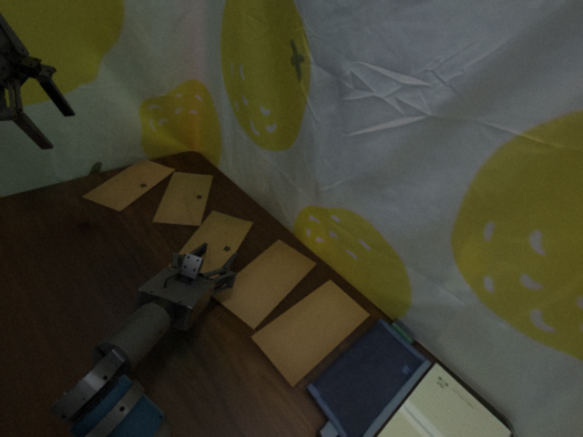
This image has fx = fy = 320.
Looking at this photo, what's the depth of the spot at pixel (385, 430)? Round it.
Answer:
About 0.47 m from the camera.
Hey, which is nearer the camera, the spot at pixel (276, 322) or the blue zipper pouch @ (352, 403)?
Answer:
The blue zipper pouch @ (352, 403), it seems.
which of the tan envelope @ (186, 199) and the spot at pixel (438, 365) does the camera see from farther away
Answer:
The tan envelope @ (186, 199) is the more distant one.
What depth does the camera see the spot at pixel (49, 70) at? Round it.
Answer:
The spot at pixel (49, 70) sits about 0.59 m away.
distance from camera to the spot at pixel (363, 318)? Round it.
Answer:
Looks like 0.61 m.
What is the true 3D distance from the tan envelope @ (186, 199) to the spot at pixel (363, 318)? Round it.
Answer:
That's roughly 0.50 m.
